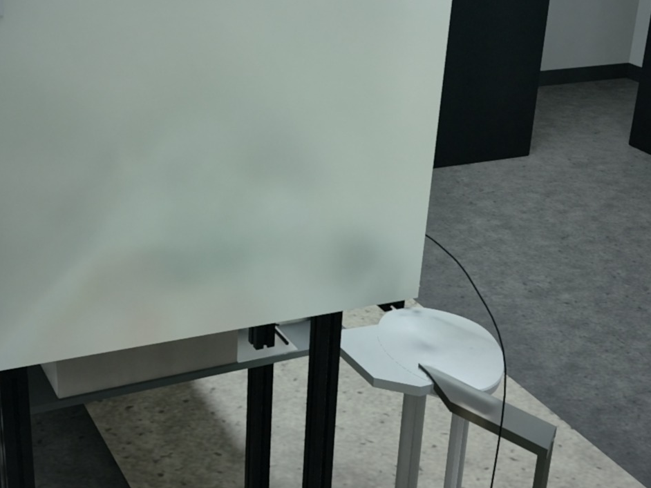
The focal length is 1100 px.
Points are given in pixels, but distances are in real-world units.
distance between pixel column 165, row 362 and pixel column 329, row 82	0.7 metres
pixel column 329, row 82 depth value	1.6 metres
line length pixel column 70, row 421 to pixel column 517, row 460	1.1 metres
pixel column 517, row 460 z distance from camera	2.5 metres
